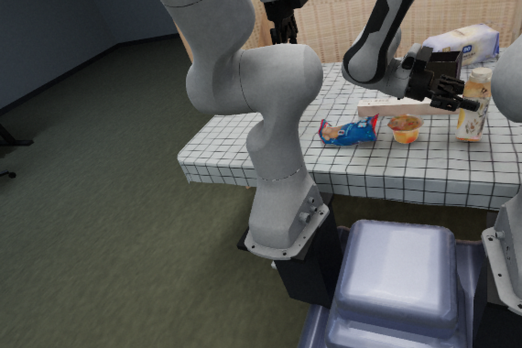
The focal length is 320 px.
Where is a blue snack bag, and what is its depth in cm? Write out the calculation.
Pixel: (339, 133)
Edge pixels: (318, 134), (374, 128)
Span in the image = √((374 − 318)² + (134 − 128)²) = 56 px
Physical span ≈ 16.6 cm
Depth = focal length × physical span / span in the image = 320 × 16.6 / 56 = 94.9 cm
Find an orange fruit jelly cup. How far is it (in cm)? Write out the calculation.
Pixel: (407, 128)
Edge pixels: (393, 134), (422, 119)
Span in the image = √((422 − 393)² + (134 − 119)²) = 33 px
Physical span ≈ 8.6 cm
Depth = focal length × physical span / span in the image = 320 × 8.6 / 33 = 83.4 cm
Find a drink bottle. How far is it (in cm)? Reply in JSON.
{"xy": [473, 125], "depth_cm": 78.3}
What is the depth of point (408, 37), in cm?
147.3
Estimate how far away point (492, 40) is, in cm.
110.3
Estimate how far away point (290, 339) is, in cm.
128.9
